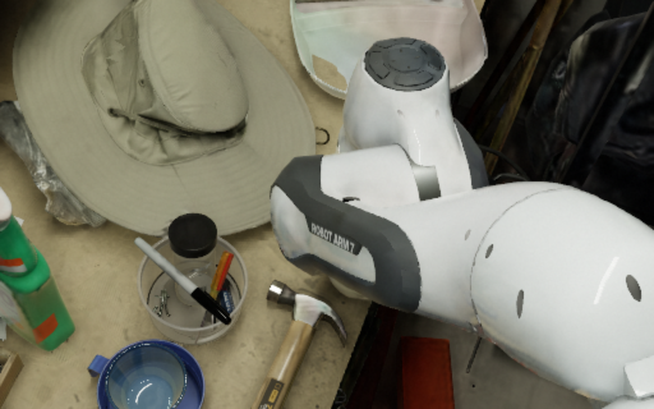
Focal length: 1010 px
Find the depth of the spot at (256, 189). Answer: About 1143 millimetres
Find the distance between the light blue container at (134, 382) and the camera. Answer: About 1042 millimetres
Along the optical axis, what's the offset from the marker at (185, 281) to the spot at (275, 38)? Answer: About 267 millimetres
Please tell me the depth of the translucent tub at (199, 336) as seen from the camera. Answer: About 1055 millimetres
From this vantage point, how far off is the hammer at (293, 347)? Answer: About 1068 millimetres
